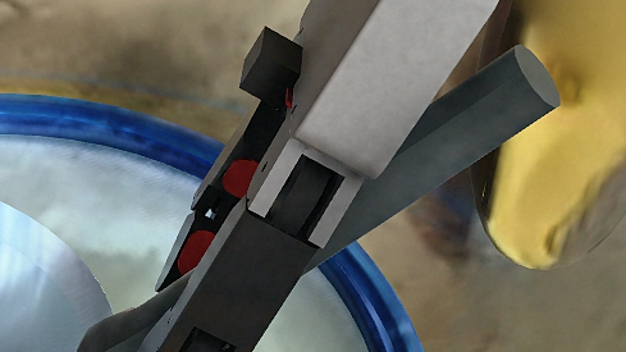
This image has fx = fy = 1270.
- depth offset pixel (x=525, y=176) relative to pixel (x=512, y=87): 34.3 centimeters.
- depth offset pixel (x=169, y=292) relative to pixel (x=368, y=22): 15.4 centimeters.
- depth offset pixel (x=7, y=222) relative to pixel (x=471, y=155): 21.0 centimeters.
- pixel (x=169, y=292) distance from pixel (x=512, y=87): 23.2 centimeters.
- lens-to-pixel (x=503, y=88) distance: 59.0 centimeters.
